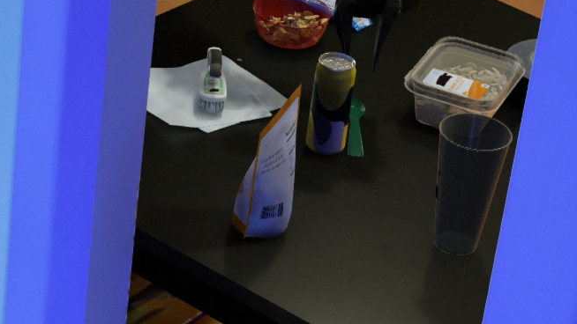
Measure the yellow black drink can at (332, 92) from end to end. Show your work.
Actual size ≈ 14.7 cm
Edge pixels: (323, 155), (338, 52)
Size in pixels = √((338 − 323)² + (155 − 52)²) = 104 px
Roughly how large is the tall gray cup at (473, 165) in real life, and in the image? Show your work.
Actual size ≈ 18.6 cm
Edge pixels: (468, 253), (477, 113)
Size in pixels = √((477 − 468)² + (253 − 113)²) = 140 px
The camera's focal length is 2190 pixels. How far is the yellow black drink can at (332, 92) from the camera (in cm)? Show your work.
Distance = focal length × actual size ÷ size in pixels = 2190 × 14.7 ÷ 104 = 309.5 cm
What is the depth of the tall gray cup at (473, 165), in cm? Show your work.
Distance = focal length × actual size ÷ size in pixels = 2190 × 18.6 ÷ 140 = 291.0 cm
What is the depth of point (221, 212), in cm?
292.1
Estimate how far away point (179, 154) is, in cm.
304.0
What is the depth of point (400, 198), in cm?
300.1
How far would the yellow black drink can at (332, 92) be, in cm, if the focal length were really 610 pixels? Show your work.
Distance = focal length × actual size ÷ size in pixels = 610 × 14.7 ÷ 104 = 86.2 cm
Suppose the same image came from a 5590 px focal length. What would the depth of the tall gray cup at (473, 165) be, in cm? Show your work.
Distance = focal length × actual size ÷ size in pixels = 5590 × 18.6 ÷ 140 = 742.7 cm
